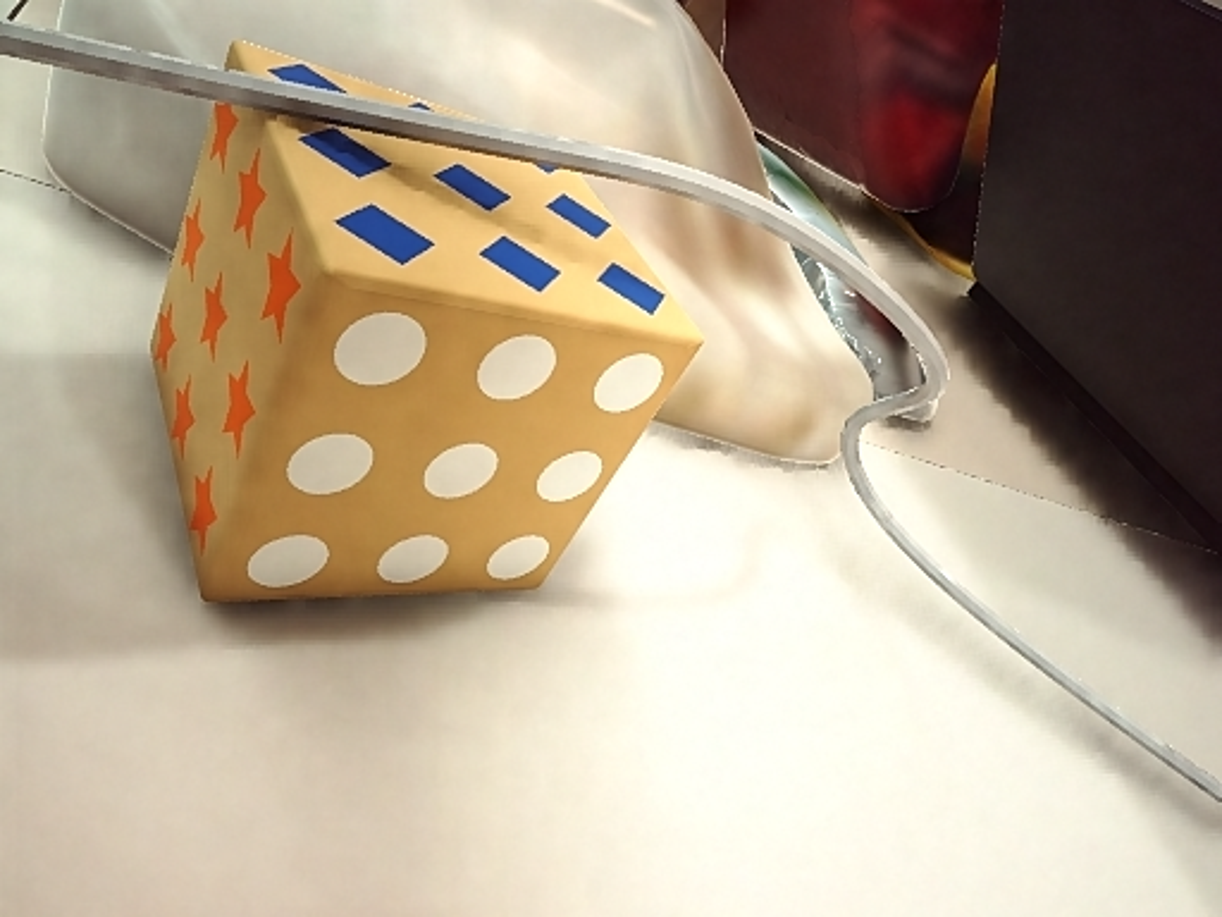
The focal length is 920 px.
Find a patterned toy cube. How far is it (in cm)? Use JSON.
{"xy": [497, 333], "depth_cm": 11.6}
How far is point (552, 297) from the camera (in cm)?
12.0
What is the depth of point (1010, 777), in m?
0.195
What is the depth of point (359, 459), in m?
0.122
